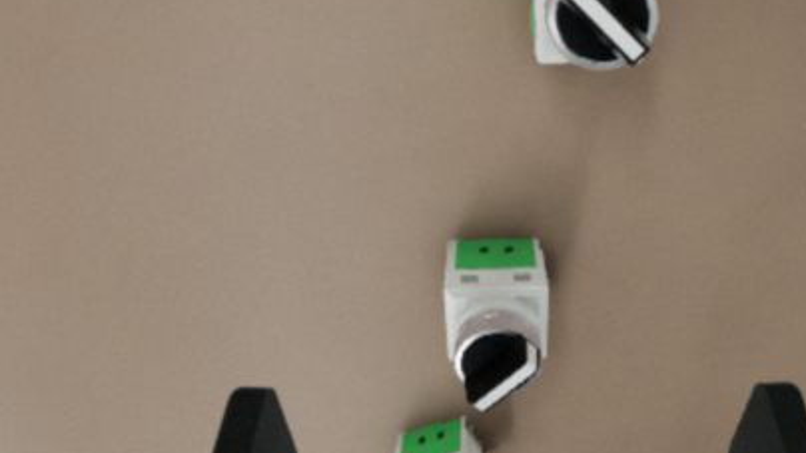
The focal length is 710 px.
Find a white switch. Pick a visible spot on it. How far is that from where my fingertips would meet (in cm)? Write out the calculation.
Where the fingertips would meet: at (514, 381), depth: about 11.3 cm
White switch: at (507, 356), depth: about 21.5 cm
Ahead = object depth - fingertip depth = 21.5 - 11.3 = 10.2 cm
Right of the fingertips: about 0.1 cm
Down from the fingertips: about 0.5 cm
Straight-line distance = sqrt(ahead^2 + right^2 + down^2) = sqrt(10.2^2 + 0.1^2 + 0.5^2) = 10.2 cm
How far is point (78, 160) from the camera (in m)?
0.243
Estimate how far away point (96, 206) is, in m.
0.254
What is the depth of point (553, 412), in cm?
31.5
